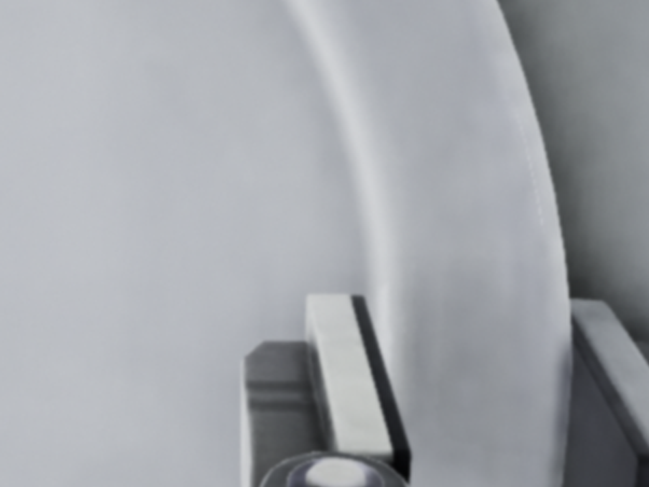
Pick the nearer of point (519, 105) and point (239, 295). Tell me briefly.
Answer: Point (519, 105), by the look of it.
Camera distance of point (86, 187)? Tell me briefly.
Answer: 0.203 m.
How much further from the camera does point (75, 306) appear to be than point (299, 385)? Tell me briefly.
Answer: Approximately 0.065 m.
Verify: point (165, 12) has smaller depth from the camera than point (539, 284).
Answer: no
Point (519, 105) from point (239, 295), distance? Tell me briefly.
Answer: It's about 0.061 m.
